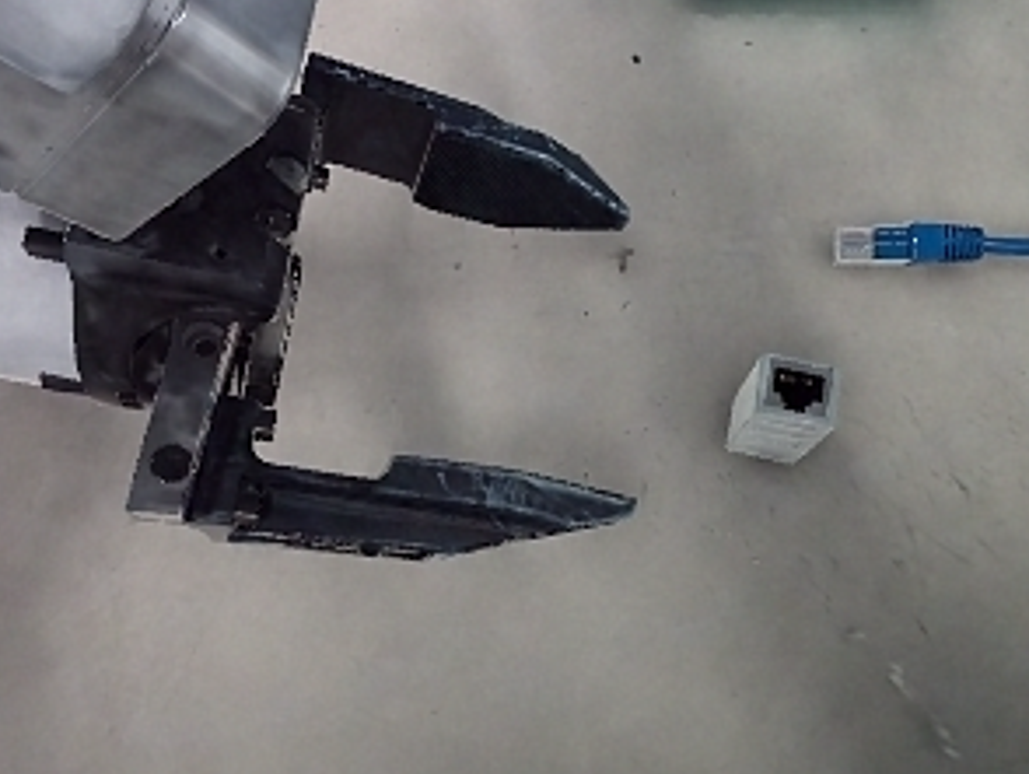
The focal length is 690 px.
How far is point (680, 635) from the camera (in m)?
0.184
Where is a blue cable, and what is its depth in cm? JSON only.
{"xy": [946, 243], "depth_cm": 21.0}
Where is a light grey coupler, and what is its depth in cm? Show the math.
Pixel: (775, 422)
Endpoints: (735, 399), (836, 419)
Span in the image = sqrt((836 - 735)^2 + (419 - 399)^2) = 103 px
Real span: about 2.8 cm
Depth = focal length * real span / span in the image = 690 * 2.8 / 103 = 18.8 cm
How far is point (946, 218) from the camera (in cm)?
22.4
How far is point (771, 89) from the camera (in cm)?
24.7
